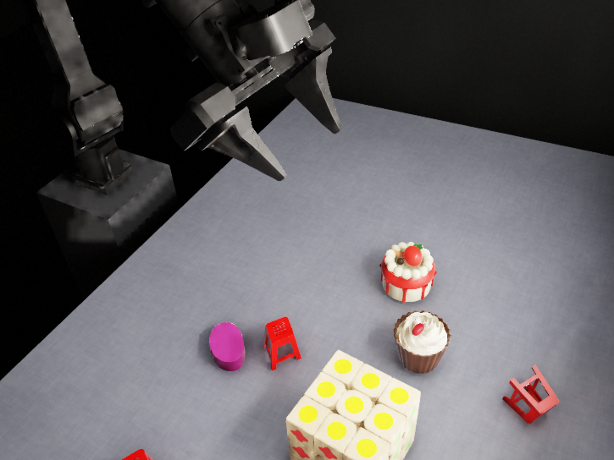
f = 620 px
(1) What is the depth separation between the puzzle cube at (x=357, y=431) and the toy cupcake at (x=428, y=344), the farther of the two, in m?
Solution: The toy cupcake at (x=428, y=344) sits 0.107 metres further back.
(2) What is the depth separation between the spot at (x=594, y=385) and the spot at (x=295, y=203), the farther of the two, in m?
Solution: The spot at (x=295, y=203) sits 0.234 metres further back.
(3) What is the depth separation between the purple cylinder at (x=231, y=347) and the spot at (x=402, y=112), the farther of the two, in m?
Solution: The spot at (x=402, y=112) sits 0.362 metres further back.
(4) Give the 3D distance separating the spot at (x=604, y=4) and the purple cylinder at (x=231, y=347). Answer in m.
Solution: 0.660 metres
(5) Looking at this photo, what's the depth of the red toy stool at (x=537, y=404), in m?
Solution: The red toy stool at (x=537, y=404) sits about 0.594 metres away.
(6) Along the optical axis, what's the offset from the spot at (x=604, y=4) to the spot at (x=199, y=161), in m?
Solution: Just about 1.407 metres.
(7) What is the Euclidean distance between the toy cupcake at (x=428, y=344) and the puzzle cube at (x=357, y=431), in m?
Solution: About 0.144 metres.
